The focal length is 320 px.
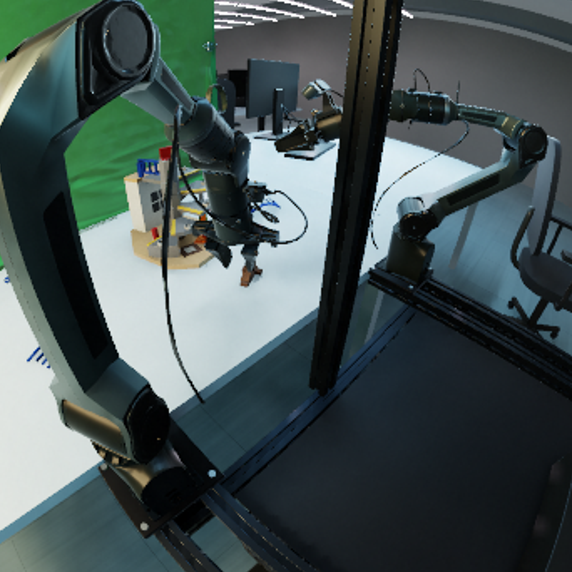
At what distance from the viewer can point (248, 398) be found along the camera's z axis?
4.071 ft

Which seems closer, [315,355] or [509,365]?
[315,355]

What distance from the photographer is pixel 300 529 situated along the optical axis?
29.7 cm

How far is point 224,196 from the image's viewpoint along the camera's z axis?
1.361 feet

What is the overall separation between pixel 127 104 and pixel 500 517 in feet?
3.971

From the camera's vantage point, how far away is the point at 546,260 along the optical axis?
1359mm

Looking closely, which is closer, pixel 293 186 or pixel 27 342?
pixel 27 342

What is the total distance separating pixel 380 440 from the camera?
39.3 cm

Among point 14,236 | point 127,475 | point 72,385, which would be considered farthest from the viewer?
point 127,475

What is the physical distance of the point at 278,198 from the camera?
970mm

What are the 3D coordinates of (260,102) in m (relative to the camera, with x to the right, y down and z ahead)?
(-0.152, -1.005, 1.578)

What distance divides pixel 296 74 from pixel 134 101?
77.16 inches

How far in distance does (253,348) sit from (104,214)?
685mm

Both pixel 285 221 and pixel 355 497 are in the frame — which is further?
pixel 285 221

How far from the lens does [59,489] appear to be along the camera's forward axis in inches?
10.68

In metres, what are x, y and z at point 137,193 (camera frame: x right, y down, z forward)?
(-0.348, -0.221, 0.688)

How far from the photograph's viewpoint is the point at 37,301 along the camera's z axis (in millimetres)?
152

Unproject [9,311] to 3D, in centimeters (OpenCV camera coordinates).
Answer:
(-60.0, 4.3, 51.8)

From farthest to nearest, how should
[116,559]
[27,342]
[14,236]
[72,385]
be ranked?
[116,559] → [27,342] → [72,385] → [14,236]

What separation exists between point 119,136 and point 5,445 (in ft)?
2.695

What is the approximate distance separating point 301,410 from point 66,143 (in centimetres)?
42.3

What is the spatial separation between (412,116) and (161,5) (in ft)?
2.626

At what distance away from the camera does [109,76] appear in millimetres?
133
